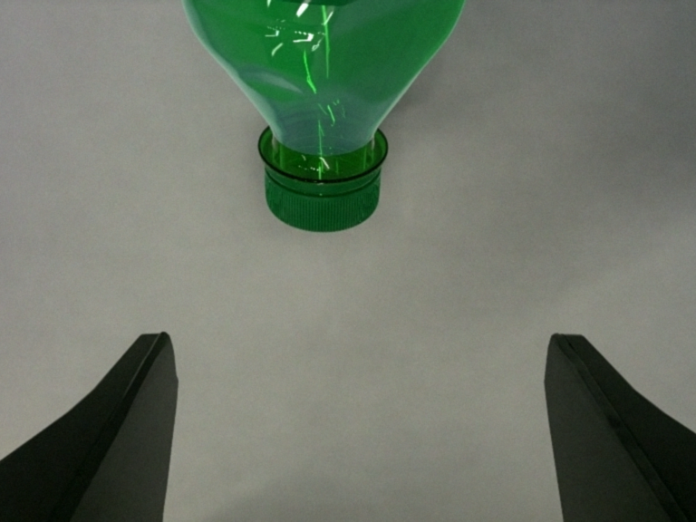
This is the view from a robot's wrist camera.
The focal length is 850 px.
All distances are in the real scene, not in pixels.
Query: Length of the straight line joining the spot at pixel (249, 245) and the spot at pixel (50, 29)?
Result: approx. 8.8 centimetres
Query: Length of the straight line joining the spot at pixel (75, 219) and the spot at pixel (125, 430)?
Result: approx. 14.1 centimetres
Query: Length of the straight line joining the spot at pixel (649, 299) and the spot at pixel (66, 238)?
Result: approx. 19.6 centimetres
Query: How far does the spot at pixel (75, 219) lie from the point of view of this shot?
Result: approx. 26.4 centimetres
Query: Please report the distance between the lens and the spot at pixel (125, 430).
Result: approx. 13.7 centimetres
